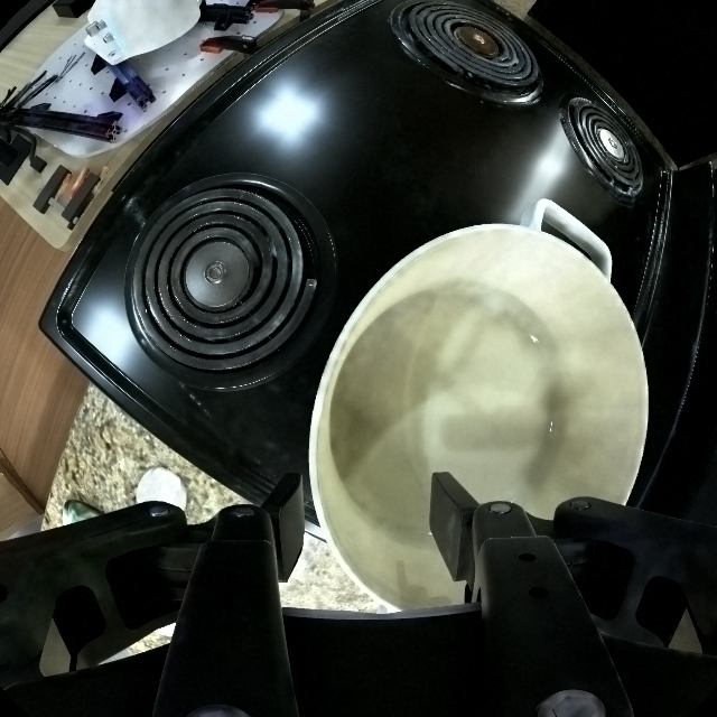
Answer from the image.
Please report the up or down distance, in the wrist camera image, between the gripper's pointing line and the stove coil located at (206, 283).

11.5 centimetres up.

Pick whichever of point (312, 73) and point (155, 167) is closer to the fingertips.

Point (155, 167).

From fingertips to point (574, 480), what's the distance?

22.7 centimetres.

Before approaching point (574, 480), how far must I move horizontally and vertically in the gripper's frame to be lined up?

18.3 centimetres right, then 4.7 centimetres down.

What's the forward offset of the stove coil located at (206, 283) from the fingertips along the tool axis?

11.9 centimetres.

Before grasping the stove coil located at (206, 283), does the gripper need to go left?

Yes.

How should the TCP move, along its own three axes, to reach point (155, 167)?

18.9 centimetres left, then 23.1 centimetres up, then 10.7 centimetres forward.

